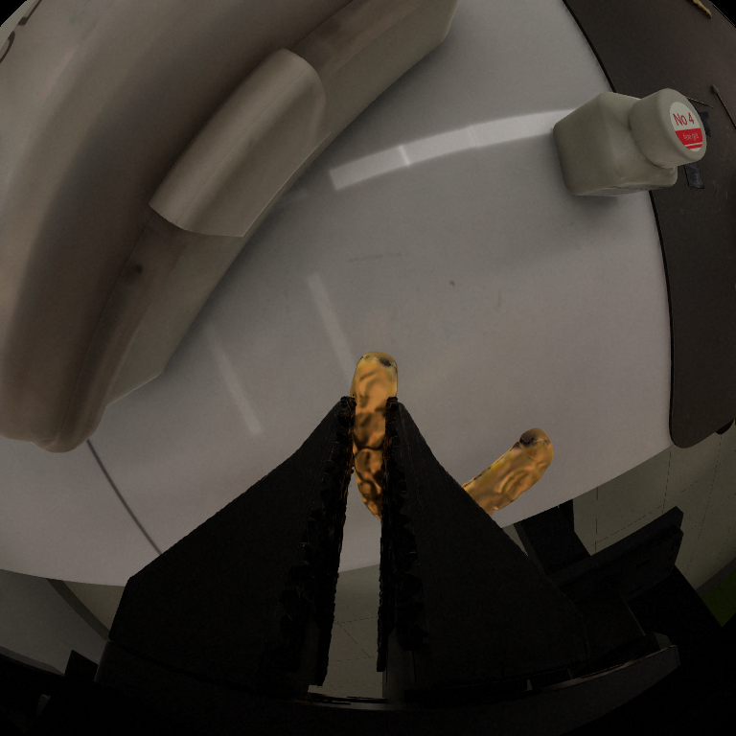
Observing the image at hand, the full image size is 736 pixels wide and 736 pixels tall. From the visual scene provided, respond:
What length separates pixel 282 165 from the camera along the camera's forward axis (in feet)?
0.295

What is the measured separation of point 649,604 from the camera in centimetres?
41.7

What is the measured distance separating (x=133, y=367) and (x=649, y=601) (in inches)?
34.61

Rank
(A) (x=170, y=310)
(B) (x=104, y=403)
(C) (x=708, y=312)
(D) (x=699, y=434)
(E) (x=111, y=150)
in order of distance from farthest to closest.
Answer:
(D) (x=699, y=434), (C) (x=708, y=312), (A) (x=170, y=310), (B) (x=104, y=403), (E) (x=111, y=150)

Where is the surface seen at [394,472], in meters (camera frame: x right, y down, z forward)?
(0.005, 0.020, 0.064)

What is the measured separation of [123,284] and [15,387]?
0.047 meters

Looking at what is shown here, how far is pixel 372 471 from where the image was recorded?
0.334ft

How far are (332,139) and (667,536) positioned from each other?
350 millimetres

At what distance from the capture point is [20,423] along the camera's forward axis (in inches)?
2.74

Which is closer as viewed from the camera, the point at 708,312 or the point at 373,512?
the point at 373,512

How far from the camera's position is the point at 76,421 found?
0.292ft

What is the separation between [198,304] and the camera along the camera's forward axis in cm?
14.9

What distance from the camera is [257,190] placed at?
89mm

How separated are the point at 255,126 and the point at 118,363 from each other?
8.2cm

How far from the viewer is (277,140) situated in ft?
0.238

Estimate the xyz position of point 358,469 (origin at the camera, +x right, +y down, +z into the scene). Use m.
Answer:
(-0.003, 0.030, 0.101)

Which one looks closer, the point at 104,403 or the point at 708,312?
the point at 104,403

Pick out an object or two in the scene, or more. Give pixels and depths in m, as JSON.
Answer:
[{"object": "white polish powder bottle", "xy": [596, 170], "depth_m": 0.109}]
